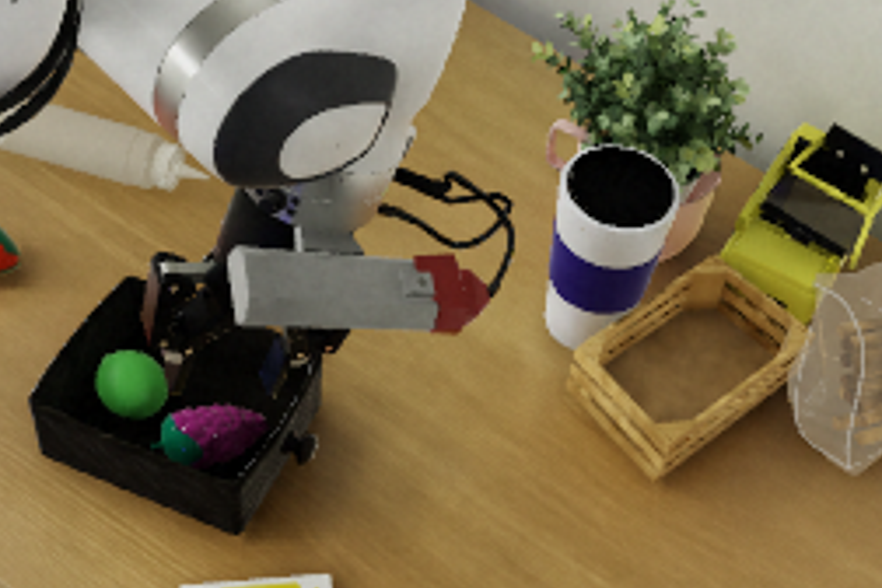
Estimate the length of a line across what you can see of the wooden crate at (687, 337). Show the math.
Physical span ≈ 12.0 cm
Edge pixels: (644, 304), (734, 421)
Span in pixels = √((734 − 644)² + (421 − 304)²) = 148 px
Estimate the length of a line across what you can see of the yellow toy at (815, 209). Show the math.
Physical span ≈ 15.5 cm
Edge pixels: (763, 291), (860, 140)
Span in pixels = √((860 − 763)² + (291 − 140)²) = 179 px
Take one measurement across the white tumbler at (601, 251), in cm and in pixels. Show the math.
Physical span ≈ 8.0 cm
Edge pixels: (553, 244), (657, 259)
Span in pixels = √((657 − 553)² + (259 − 244)²) = 105 px
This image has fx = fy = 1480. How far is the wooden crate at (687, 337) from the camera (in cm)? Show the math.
Depth = focal length × physical span / span in pixels = 1480 × 12.0 / 148 = 120.0 cm
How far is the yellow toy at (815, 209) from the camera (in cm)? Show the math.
Depth = focal length × physical span / span in pixels = 1480 × 15.5 / 179 = 128.2 cm
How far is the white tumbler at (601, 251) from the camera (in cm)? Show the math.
Depth = focal length × physical span / span in pixels = 1480 × 8.0 / 105 = 112.8 cm
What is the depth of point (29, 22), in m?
0.523
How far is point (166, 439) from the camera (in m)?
1.058
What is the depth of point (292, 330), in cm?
94.4
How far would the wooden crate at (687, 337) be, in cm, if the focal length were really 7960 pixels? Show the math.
Depth = focal length × physical span / span in pixels = 7960 × 12.0 / 148 = 645.4 cm
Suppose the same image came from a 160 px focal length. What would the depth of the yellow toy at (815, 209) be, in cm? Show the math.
Depth = focal length × physical span / span in pixels = 160 × 15.5 / 179 = 13.9 cm
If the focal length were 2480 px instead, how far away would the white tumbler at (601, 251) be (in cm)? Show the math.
Depth = focal length × physical span / span in pixels = 2480 × 8.0 / 105 = 189.0 cm
